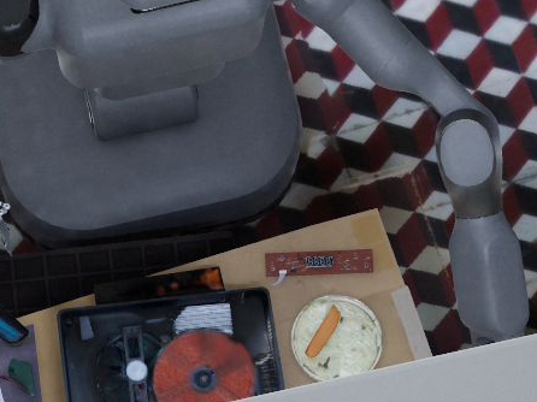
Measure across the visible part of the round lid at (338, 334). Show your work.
Real span ≈ 15.1 cm
Edges: (291, 345), (380, 325)
Apparent span = √((380 − 291)² + (345 − 325)²) = 91 px
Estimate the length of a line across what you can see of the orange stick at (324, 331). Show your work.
Real span ≈ 9.2 cm
Edges: (309, 357), (338, 310)
Apparent span = √((338 − 309)² + (357 − 310)²) = 55 px
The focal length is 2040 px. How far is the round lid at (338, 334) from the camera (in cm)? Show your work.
Depth = focal length × real span ÷ apparent span = 2040 × 15.1 ÷ 91 = 338.5 cm
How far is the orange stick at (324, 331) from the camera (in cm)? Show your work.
Depth = focal length × real span ÷ apparent span = 2040 × 9.2 ÷ 55 = 341.2 cm
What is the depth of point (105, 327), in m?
3.295
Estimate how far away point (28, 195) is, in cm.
375.8
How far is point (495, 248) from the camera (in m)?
2.944
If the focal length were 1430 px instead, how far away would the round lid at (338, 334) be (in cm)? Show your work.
Depth = focal length × real span ÷ apparent span = 1430 × 15.1 ÷ 91 = 237.3 cm
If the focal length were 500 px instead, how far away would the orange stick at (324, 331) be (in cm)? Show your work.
Depth = focal length × real span ÷ apparent span = 500 × 9.2 ÷ 55 = 83.6 cm
